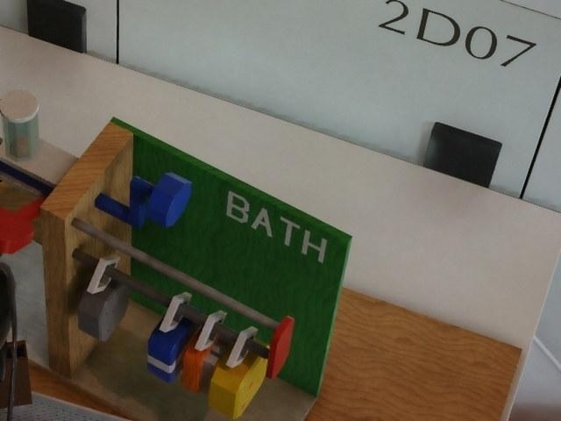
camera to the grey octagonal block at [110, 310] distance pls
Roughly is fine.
The grey octagonal block at [110, 310] sits about 1.2 m away.

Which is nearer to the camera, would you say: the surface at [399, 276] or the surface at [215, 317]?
The surface at [215, 317] is in front.

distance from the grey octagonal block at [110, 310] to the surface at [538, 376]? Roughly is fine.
It comes to 0.6 m.

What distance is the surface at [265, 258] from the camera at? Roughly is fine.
It's about 1.2 m away.

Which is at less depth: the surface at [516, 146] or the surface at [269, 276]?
The surface at [269, 276] is the nearer one.

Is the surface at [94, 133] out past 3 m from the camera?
no

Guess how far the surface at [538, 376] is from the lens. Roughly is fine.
About 1.6 m.

